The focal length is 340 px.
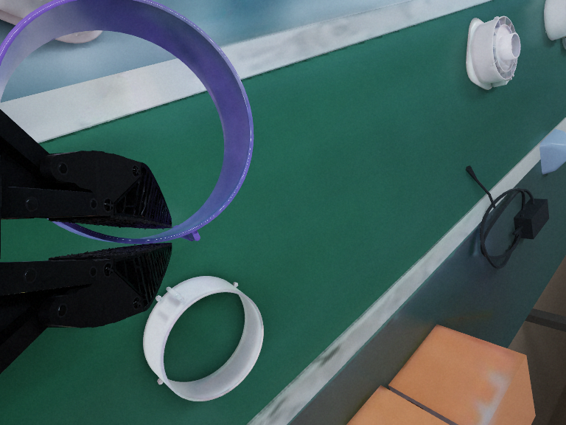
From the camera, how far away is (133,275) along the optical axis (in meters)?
0.143

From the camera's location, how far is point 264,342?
1.506ft

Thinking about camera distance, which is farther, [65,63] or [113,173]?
[65,63]

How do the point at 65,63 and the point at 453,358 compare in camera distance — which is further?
the point at 453,358

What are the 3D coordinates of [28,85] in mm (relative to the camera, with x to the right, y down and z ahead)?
(-216, -108, 289)

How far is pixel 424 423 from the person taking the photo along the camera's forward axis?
20.54 inches

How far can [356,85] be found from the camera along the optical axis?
530 millimetres

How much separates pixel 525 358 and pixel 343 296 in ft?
1.107

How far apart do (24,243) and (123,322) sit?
118 mm

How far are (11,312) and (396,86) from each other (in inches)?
24.12

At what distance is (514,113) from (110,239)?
1.021m

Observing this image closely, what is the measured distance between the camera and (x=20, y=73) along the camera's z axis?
28.6 cm

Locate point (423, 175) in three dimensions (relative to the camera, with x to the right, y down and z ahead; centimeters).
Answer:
(26.9, -7.1, 65.4)

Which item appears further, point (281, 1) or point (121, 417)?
point (281, 1)

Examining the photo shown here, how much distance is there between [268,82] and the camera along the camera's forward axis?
0.435 metres

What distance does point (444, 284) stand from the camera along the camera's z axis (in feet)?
2.356

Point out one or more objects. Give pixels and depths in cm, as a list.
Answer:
- purple ring [102,15]: 17.4 cm
- white ring [240,362]: 40.8 cm

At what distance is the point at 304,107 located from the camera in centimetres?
47.2
